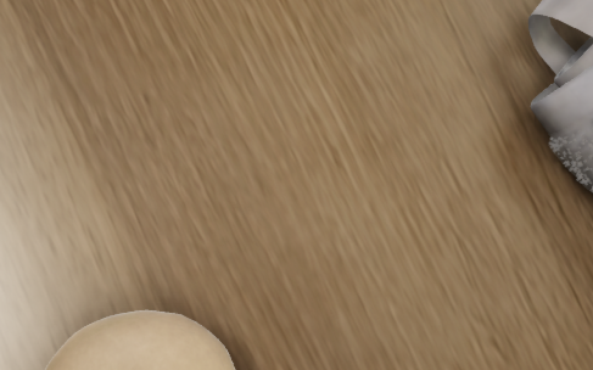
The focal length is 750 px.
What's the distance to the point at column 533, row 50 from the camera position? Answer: 24.0 cm
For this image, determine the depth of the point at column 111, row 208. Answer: 21.6 cm
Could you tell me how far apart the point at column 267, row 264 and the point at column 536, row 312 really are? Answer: 7.9 cm
